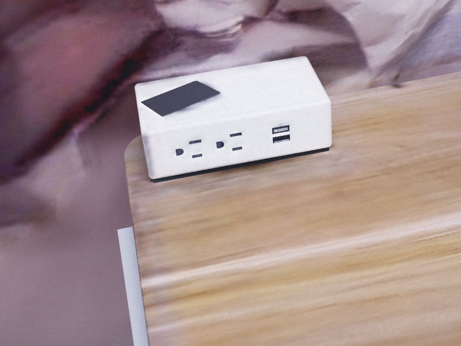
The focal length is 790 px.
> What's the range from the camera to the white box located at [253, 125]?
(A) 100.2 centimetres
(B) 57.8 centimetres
B
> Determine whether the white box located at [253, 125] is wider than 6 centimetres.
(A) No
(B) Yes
B
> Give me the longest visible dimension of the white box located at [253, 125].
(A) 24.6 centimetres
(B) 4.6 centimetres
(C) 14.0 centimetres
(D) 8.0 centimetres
C
